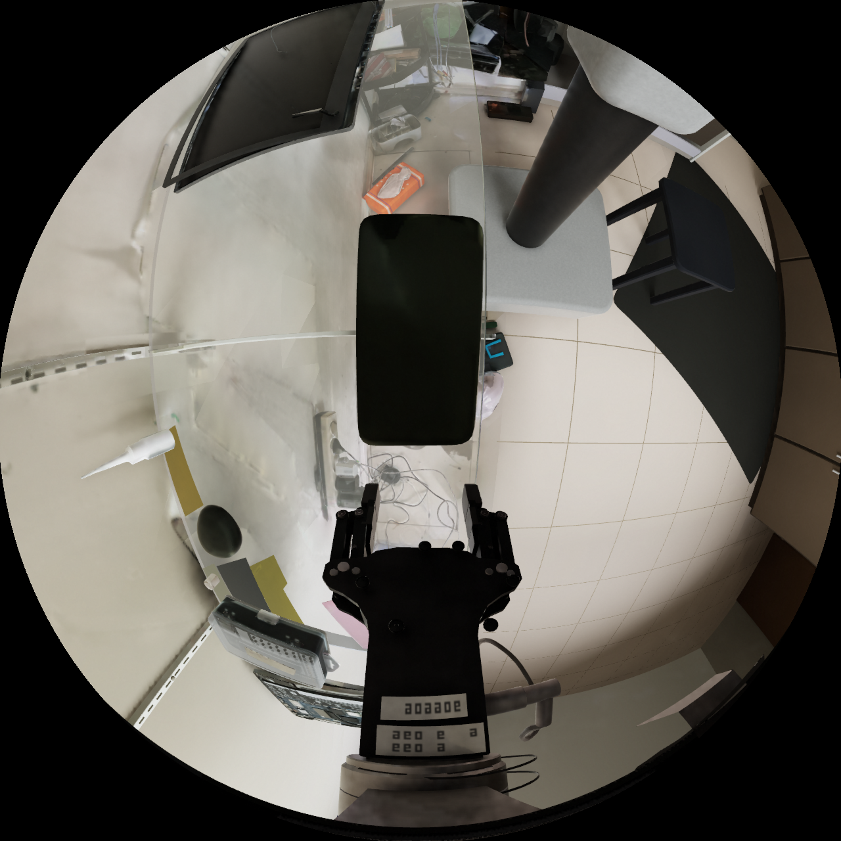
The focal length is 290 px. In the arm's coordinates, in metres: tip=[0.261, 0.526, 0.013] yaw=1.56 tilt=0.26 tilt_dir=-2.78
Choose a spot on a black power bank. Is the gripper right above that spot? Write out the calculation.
Black power bank: at (409, 334)
Spot straight below the gripper: (425, 471)
Error right in the image ≈ -0.009 m
Error up in the image ≈ 0.099 m
Image right, in the arm's axes = (cos(yaw), sin(yaw)) = (cos(1.56), sin(1.56)) = (0.011, 1.000)
Image up, in the arm's axes = (-sin(yaw), cos(yaw)) = (-1.000, 0.011)
Move = error right × image right + error up × image up = -0.009 × (0.011, 1.000) + 0.099 × (-1.000, 0.011) = (-0.099, -0.008) m
Goal = tip + move = (0.261, 0.526) + (-0.099, -0.008) = (0.162, 0.518) m
Length of the move = √((-0.099)² + (-0.008)²) = 0.099 m
Lined up (within 0.02 m)? 0.099 ≥ 0.02, so no
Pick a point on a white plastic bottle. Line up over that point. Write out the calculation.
White plastic bottle: at (156, 441)
Spot straight below the gripper: (425, 471)
Error right in the image ≈ -0.274 m
Error up in the image ≈ 0.015 m
Image right, in the arm's axes = (cos(yaw), sin(yaw)) = (cos(1.56), sin(1.56)) = (0.011, 1.000)
Image up, in the arm's axes = (-sin(yaw), cos(yaw)) = (-1.000, 0.011)
Move = error right × image right + error up × image up = -0.274 × (0.011, 1.000) + 0.015 × (-1.000, 0.011) = (-0.018, -0.274) m
Goal = tip + move = (0.261, 0.526) + (-0.018, -0.274) = (0.243, 0.252) m
Length of the move = √((-0.018)² + (-0.274)²) = 0.275 m
Already lined up (within 0.02 m)? 0.275 ≥ 0.02, so no
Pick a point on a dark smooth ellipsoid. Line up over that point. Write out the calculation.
Dark smooth ellipsoid: at (213, 537)
Spot straight below the gripper: (425, 471)
Error right in the image ≈ -0.214 m
Error up in the image ≈ -0.083 m
Image right, in the arm's axes = (cos(yaw), sin(yaw)) = (cos(1.56), sin(1.56)) = (0.011, 1.000)
Image up, in the arm's axes = (-sin(yaw), cos(yaw)) = (-1.000, 0.011)
Move = error right × image right + error up × image up = -0.214 × (0.011, 1.000) + (-0.083) × (-1.000, 0.011) = (0.081, -0.215) m
Goal = tip + move = (0.261, 0.526) + (0.081, -0.215) = (0.342, 0.311) m
Length of the move = √(0.081² + (-0.215)²) = 0.230 m
Already lined up (within 0.02 m)? 0.230 ≥ 0.02, so no
